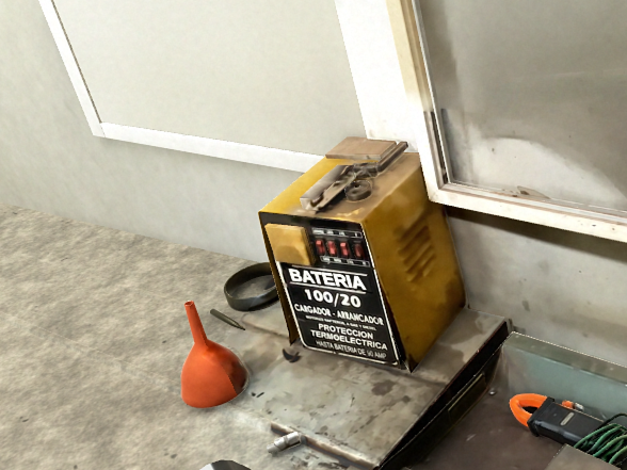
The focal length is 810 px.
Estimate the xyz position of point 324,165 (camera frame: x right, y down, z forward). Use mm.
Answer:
(18, -114, 1334)

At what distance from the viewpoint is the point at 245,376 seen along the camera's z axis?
1328 millimetres

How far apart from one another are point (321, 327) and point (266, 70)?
1.568 ft

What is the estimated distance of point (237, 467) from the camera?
0.42m

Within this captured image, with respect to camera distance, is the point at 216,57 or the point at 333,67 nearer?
the point at 333,67

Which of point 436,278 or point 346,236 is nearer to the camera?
point 346,236

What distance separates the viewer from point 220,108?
1.62 meters

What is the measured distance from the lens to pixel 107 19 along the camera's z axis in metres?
1.75

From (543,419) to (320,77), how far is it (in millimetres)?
676

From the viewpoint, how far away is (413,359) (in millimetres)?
1253

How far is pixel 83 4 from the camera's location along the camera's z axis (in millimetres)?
1790

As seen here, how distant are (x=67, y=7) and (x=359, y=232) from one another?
3.469ft

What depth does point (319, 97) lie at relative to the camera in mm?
1398

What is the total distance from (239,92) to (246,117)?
0.175ft

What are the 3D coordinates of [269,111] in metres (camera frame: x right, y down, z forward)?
(-0.082, -0.231, 1.518)

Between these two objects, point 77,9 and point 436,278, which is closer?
point 436,278

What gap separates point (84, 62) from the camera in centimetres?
191.8
